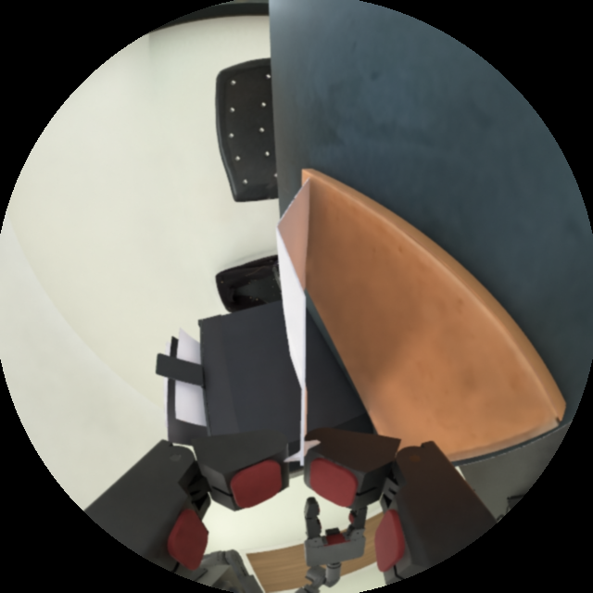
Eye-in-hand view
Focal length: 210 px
Less than 20cm between the lens and the orange brown folder near <482, 362>?
Yes.

Let me know the depth of the paper sheet near <291, 248>. Report lengths in cm.
About 21.5cm.

How far away from the viewer does the spot at pixel <403, 302> sit in cm?
About 15.0cm.

please estimate depth for the white sheet near <190, 408>
Report lengths in cm.
About 29.1cm.

Which has the lower depth value, the spot at pixel <296, 126> or the spot at pixel <492, 428>?
The spot at pixel <492, 428>.

From where this photo was taken, how far away is the spot at pixel <225, 336> in cm?
About 43.7cm.

